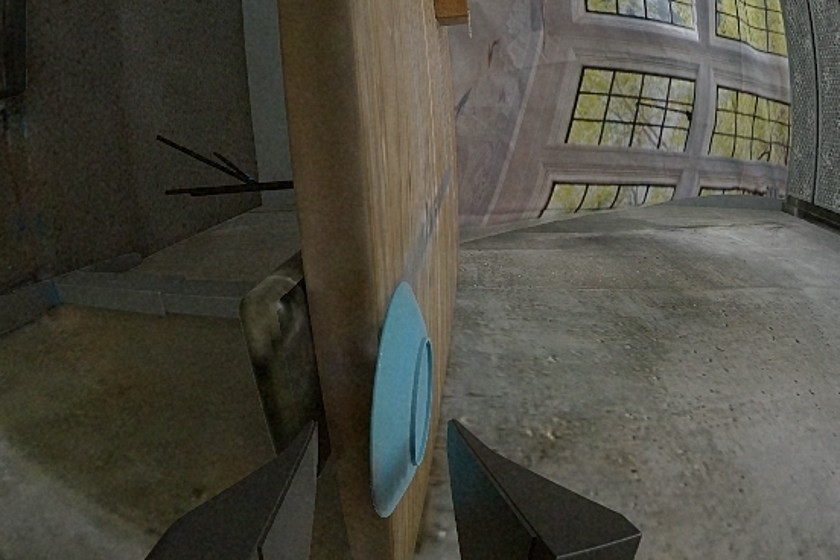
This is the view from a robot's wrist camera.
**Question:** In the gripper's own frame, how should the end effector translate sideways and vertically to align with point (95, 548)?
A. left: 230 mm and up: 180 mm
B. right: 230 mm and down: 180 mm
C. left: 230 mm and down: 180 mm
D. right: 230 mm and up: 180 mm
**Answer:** C.

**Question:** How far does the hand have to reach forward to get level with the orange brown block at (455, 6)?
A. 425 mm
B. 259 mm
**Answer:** B.

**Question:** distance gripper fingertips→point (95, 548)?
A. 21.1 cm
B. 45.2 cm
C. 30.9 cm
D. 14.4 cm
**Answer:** C.

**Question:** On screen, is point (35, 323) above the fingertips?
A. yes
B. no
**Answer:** A.

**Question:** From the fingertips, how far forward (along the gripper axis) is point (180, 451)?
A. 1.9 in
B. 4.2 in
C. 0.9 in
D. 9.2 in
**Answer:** D.

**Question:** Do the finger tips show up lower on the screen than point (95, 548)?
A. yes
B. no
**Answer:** B.

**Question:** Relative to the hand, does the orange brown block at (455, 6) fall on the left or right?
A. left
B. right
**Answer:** B.

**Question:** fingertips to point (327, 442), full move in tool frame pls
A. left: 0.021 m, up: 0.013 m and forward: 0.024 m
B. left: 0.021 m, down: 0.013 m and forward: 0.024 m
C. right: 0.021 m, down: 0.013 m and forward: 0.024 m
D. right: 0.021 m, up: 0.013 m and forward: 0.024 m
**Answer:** B.

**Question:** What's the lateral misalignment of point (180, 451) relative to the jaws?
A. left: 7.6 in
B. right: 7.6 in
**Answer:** A.

